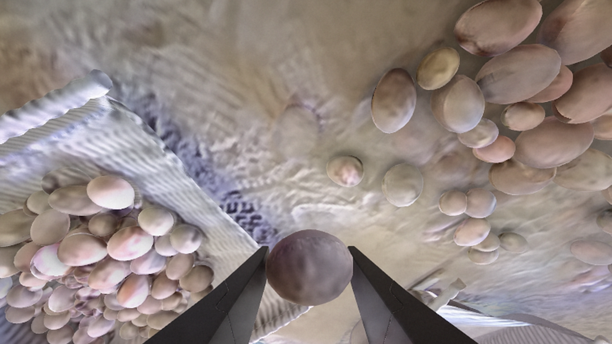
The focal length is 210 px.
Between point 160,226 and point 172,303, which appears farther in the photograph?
point 172,303

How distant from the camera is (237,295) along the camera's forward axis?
8.1 centimetres

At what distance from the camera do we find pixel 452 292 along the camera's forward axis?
35.6 centimetres

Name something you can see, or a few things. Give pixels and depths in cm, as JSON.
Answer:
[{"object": "potato", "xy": [526, 62], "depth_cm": 15.5}]

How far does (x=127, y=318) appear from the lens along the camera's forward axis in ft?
1.178

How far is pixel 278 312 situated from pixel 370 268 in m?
0.294

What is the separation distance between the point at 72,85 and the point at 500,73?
0.328 m

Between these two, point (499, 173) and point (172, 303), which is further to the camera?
point (172, 303)

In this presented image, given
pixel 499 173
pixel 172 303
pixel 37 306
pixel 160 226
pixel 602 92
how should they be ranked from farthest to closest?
1. pixel 37 306
2. pixel 172 303
3. pixel 160 226
4. pixel 499 173
5. pixel 602 92

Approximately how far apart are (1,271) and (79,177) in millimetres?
156

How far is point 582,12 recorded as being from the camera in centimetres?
14.1

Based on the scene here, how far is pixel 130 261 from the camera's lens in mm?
301

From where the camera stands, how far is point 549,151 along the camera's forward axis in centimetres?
19.8

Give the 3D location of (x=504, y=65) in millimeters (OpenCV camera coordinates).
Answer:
(153, -82, 163)

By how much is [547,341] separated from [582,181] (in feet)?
1.817

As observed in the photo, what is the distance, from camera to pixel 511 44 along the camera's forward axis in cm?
15.5

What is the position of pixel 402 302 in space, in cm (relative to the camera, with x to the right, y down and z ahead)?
(3.5, 4.8, 7.7)

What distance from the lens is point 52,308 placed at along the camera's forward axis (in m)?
0.324
